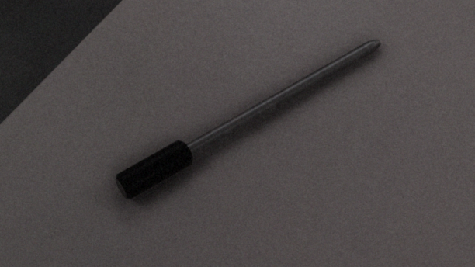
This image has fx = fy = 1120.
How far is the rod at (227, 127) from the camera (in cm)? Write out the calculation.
True span: about 14.5 cm
Endpoints: (119, 189), (379, 41)
Span in pixels = sqrt((379 - 119)^2 + (189 - 41)^2) = 299 px
Depth = focal length * true span / span in pixels = 1120 * 14.5 / 299 = 54.3 cm
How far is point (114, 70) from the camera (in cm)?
54.6
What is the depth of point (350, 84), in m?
0.533
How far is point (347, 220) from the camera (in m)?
0.491
